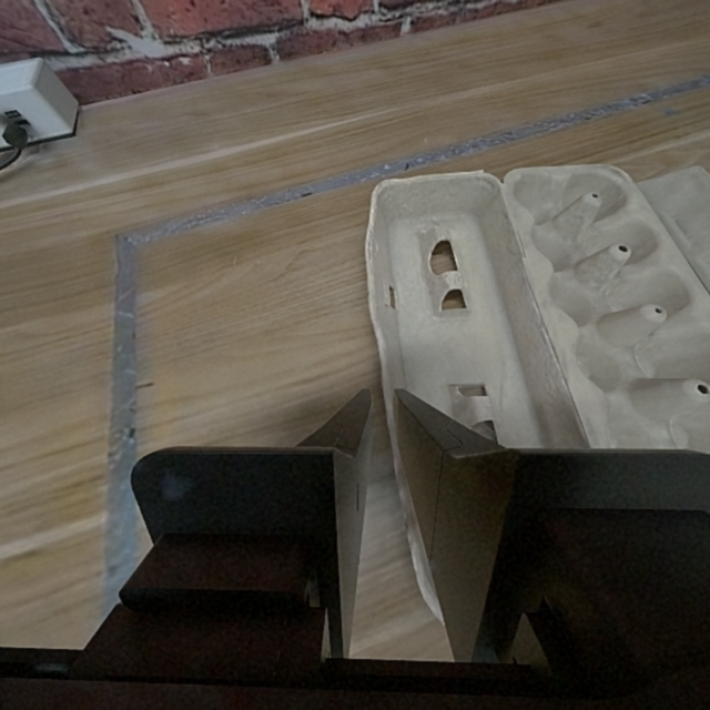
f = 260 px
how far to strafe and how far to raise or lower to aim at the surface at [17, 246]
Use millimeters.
352 mm left / 73 mm up
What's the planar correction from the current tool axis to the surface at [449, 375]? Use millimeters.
56 mm right / 21 mm down
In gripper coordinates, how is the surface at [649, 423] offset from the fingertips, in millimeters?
168 mm right / 37 mm down / 43 mm forward
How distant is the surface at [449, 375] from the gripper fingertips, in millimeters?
98 mm
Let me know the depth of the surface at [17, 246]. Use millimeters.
254 mm
